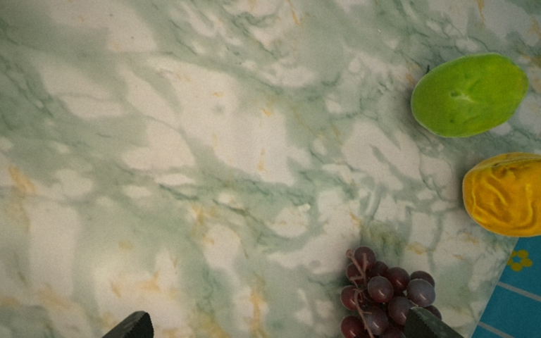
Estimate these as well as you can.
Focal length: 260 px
- What is the depth gap between the gripper fingertips and the green fruit at pixel (x=461, y=103), along the approach direction only, in cm? Roughly is fine. Return JSON.
- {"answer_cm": 12}
- What is the depth gap between the gripper fingertips and point (x=41, y=63), along the approach direction only, in cm? Roughly is fine. Return JSON.
- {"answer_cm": 10}
- What is the depth gap between the gripper fingertips and point (x=259, y=333), along the approach direction only, in cm? Roughly is fine. Return JSON.
- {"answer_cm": 7}
- What is the depth gap between the gripper fingertips and point (x=488, y=163), along the approach direction only, in cm? Roughly is fine. Return JSON.
- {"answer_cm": 16}
- wrist view, how much up or down to line the jaws with the green fruit at pixel (x=461, y=103), in cm? Roughly is fine. Return JSON. Use signs: + is up.
- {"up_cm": 6}
- Should you shift left or right to be lined up with the green fruit at pixel (x=461, y=103)? Return JSON.
- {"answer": "right"}
- by how far is point (x=259, y=333) above or below the gripper axis in the wrist cam image
I need it in cm. Roughly is fine. Return JSON. Use signs: + is up.
- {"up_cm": -11}
- The gripper needs to line up with point (x=41, y=63); what side-to-side move does that take, in cm? Roughly is fine. Return JSON. Positive means right.
- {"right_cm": -14}
